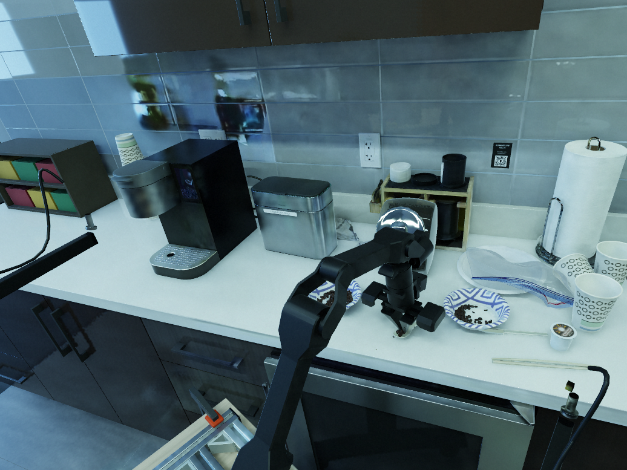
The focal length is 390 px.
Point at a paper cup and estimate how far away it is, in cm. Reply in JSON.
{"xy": [592, 290], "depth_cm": 89.3}
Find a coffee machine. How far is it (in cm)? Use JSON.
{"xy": [195, 201], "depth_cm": 116.0}
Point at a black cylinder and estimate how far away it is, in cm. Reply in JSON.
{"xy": [454, 163], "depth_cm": 109.3}
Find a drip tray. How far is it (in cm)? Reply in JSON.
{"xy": [202, 263], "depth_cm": 118.7}
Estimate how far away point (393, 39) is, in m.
1.083
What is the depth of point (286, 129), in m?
1.340
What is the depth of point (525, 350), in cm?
85.2
